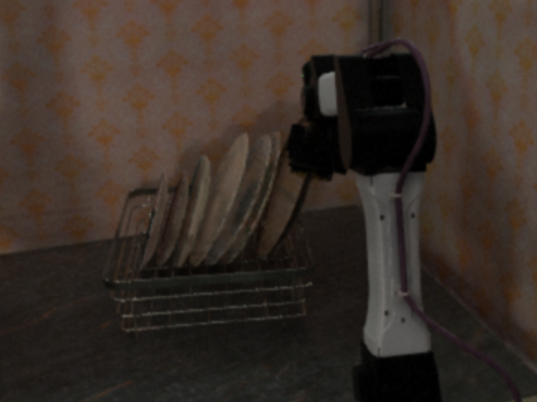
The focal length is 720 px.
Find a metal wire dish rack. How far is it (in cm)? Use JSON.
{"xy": [220, 278], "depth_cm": 104.4}
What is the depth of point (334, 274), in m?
1.279
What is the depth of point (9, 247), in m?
1.413
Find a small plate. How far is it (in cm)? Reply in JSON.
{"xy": [180, 212], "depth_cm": 121.5}
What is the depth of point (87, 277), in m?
1.303
